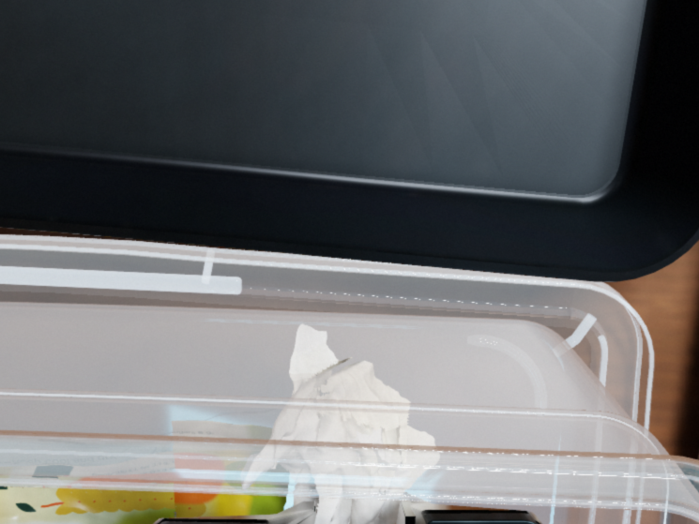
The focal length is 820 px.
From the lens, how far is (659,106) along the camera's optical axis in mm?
197

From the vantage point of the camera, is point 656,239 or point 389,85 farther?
point 389,85

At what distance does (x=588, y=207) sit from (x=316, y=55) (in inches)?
3.21

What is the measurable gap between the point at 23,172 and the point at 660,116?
0.515 feet

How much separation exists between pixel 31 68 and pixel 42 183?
3.4 cm

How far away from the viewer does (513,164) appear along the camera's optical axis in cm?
21.3

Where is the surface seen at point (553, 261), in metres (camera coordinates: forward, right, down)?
(0.180, 0.045, 0.000)

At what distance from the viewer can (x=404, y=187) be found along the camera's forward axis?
0.215 meters

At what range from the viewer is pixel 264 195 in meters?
0.203

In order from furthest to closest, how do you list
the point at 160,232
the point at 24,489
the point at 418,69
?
1. the point at 24,489
2. the point at 418,69
3. the point at 160,232

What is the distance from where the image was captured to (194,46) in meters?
0.208

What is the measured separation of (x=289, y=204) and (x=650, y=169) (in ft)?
0.295

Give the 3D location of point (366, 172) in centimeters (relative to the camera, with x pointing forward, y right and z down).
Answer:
(21.5, 0.4, -2.4)

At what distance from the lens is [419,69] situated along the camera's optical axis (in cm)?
20.8

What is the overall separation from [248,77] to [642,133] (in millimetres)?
102

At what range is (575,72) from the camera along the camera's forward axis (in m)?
0.206

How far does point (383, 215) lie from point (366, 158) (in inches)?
0.91

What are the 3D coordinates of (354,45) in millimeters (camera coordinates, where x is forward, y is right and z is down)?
(207, 1, -55)

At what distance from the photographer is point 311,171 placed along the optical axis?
21.5cm

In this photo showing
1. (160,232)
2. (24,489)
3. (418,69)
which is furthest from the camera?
(24,489)

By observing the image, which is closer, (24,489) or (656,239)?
(656,239)

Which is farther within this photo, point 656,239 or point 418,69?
point 418,69

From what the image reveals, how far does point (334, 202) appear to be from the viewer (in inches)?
7.97
